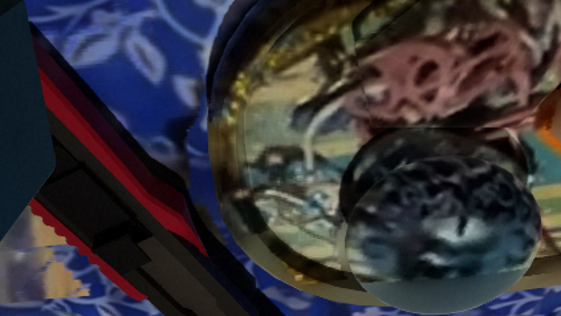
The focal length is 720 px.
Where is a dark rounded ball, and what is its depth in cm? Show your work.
Location: (450, 244)
Edge pixels: (346, 235), (540, 235)
Size in the image = 540 - 346 = 194 px
Physical size ≈ 5.2 cm
Distance = focal length * physical size / size in the image = 720 * 5.2 / 194 = 19.3 cm
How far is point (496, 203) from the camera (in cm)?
18.5
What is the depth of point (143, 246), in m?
0.207
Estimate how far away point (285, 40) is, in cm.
17.6
